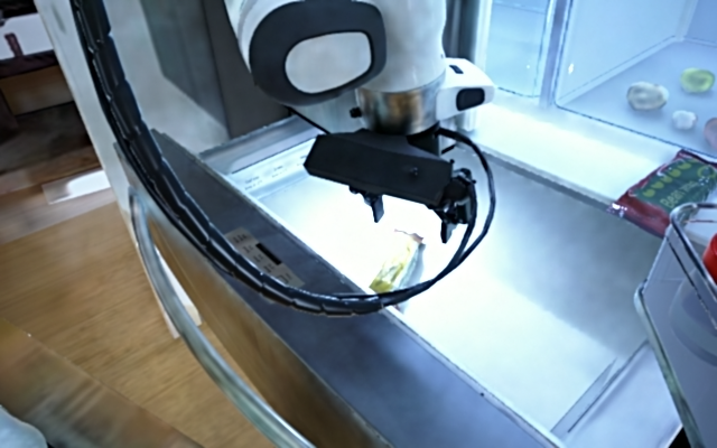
Q: dist the packet at pixel 401,258 to the spot at pixel 636,267? No need to be exact.
A: 36 centimeters
Q: Say the depth of the packet at pixel 401,258. No need to be exact.
A: 76 centimeters
Q: Find out if the spot at pixel 380,0 is farther than 16 centimeters from the camera
A: Yes
Q: Give the depth of the spot at pixel 636,267 relative to the camera. No need to be exact.
A: 76 centimeters
Q: I need to know: is the spot at pixel 471,270 over 180 centimeters from the camera?
A: No
Q: How far into the scene is the spot at pixel 428,347, counting from the camera? No need to be exact.
A: 49 centimeters
Q: Estimate how far from the lens the spot at pixel 224,390 is. No need to be exact.
A: 52 centimeters
Q: the spot at pixel 137,418 vs the spot at pixel 16,353, which is further away
A: The spot at pixel 16,353
